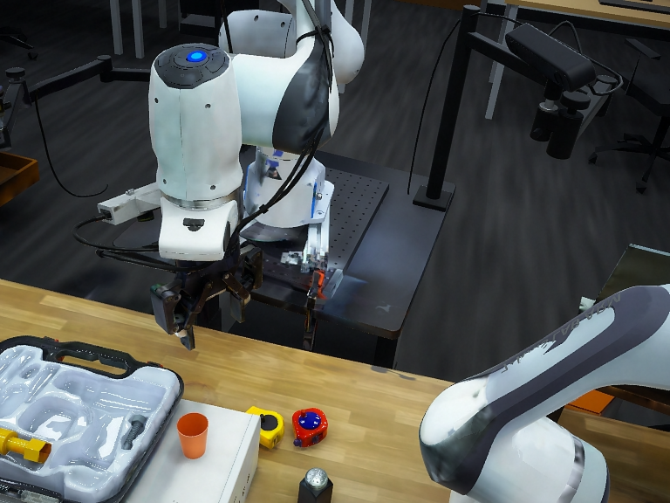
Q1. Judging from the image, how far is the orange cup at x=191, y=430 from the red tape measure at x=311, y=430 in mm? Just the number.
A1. 223

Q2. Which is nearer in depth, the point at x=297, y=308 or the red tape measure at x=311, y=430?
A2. red tape measure at x=311, y=430

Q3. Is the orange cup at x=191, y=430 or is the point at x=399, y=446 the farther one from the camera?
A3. point at x=399, y=446

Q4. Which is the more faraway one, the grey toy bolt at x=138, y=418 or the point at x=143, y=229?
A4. point at x=143, y=229

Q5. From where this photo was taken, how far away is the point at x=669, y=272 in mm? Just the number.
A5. 838

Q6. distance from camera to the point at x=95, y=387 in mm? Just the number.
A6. 928

